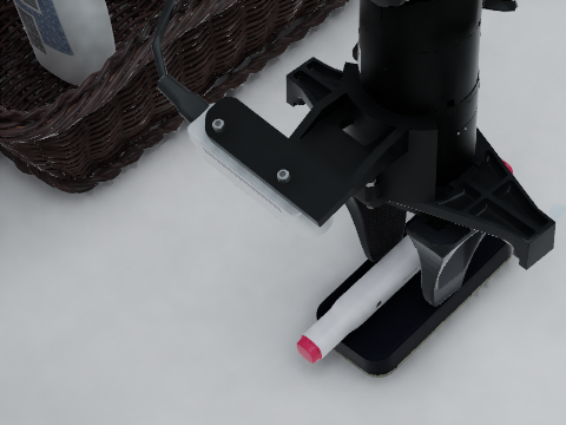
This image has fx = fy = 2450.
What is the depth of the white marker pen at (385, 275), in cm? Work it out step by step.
Physical span ≈ 1.8 cm
Edge pixels: (375, 264), (398, 289)
Span in the image = √((398 - 375)² + (289 - 264)²) = 34 px
Depth = focal length × physical span / span in the image = 2450 × 1.8 / 34 = 129.7 cm
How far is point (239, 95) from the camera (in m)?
1.387
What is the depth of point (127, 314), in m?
1.309
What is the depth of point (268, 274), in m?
1.314
